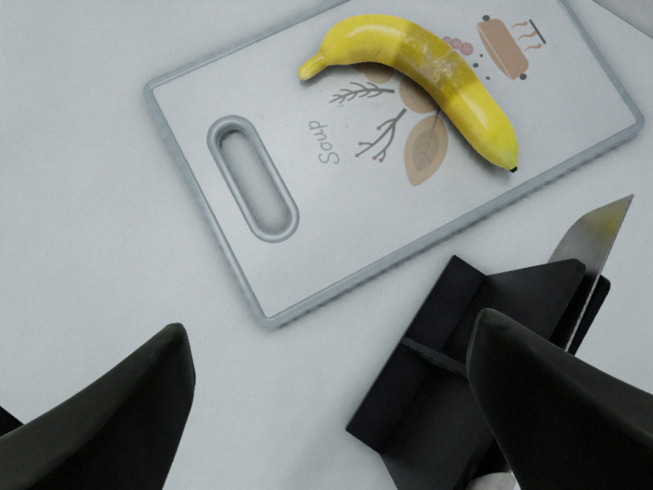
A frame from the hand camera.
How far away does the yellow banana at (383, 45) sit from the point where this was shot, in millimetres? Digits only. 320
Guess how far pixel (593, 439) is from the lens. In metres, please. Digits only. 0.064
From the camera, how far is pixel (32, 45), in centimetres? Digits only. 34.9
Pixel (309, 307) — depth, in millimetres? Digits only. 314
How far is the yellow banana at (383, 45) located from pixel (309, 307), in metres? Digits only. 0.209
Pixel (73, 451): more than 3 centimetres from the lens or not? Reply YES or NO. YES.
